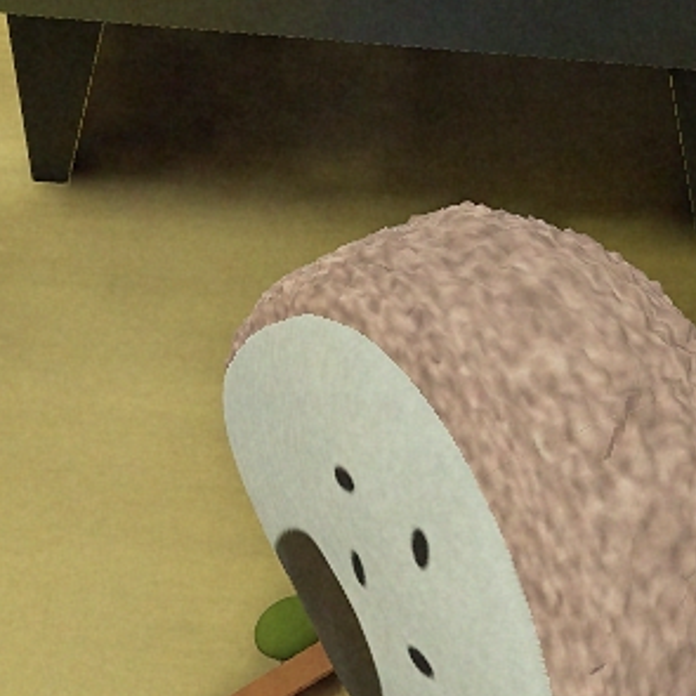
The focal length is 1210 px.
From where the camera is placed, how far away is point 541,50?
0.35 metres

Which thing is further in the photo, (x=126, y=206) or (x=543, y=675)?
(x=126, y=206)

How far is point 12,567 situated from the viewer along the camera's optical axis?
1.364 ft

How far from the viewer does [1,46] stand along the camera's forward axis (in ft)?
1.65

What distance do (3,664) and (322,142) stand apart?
0.740ft

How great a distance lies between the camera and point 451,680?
29.8 cm

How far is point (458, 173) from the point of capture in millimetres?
475

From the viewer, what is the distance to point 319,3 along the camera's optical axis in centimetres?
34.4

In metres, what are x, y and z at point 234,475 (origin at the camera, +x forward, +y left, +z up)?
(0.427, 0.039, -0.045)

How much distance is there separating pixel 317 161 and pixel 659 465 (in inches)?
9.29

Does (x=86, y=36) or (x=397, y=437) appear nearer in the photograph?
(x=397, y=437)

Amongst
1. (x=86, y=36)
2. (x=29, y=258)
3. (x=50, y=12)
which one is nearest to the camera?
(x=50, y=12)

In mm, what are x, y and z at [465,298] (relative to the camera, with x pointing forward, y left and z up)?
(304, -30, 12)

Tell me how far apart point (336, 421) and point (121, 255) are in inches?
6.70

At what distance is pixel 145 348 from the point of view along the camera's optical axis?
0.45m

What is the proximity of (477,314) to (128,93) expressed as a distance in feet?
0.81

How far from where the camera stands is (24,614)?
0.41 metres
